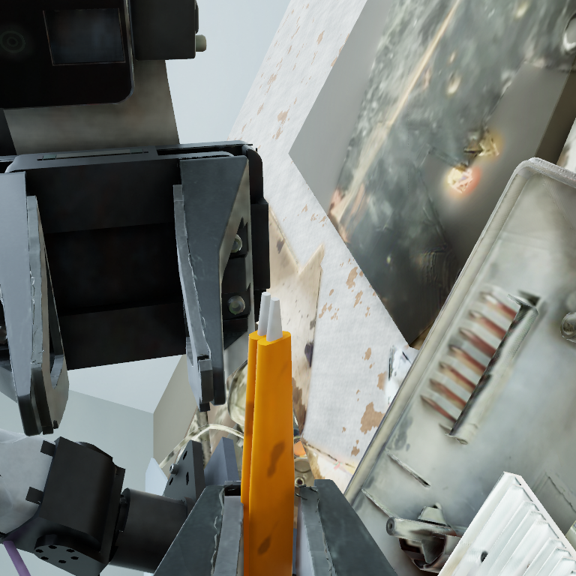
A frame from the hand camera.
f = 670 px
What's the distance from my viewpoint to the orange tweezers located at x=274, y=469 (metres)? 0.084 metres
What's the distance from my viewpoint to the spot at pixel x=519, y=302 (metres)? 0.301 metres
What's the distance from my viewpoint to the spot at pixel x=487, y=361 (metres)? 0.315 metres
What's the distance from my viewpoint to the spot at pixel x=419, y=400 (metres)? 0.334 metres
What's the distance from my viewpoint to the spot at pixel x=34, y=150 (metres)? 0.215 metres
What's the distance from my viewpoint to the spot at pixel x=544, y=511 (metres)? 0.259 metres
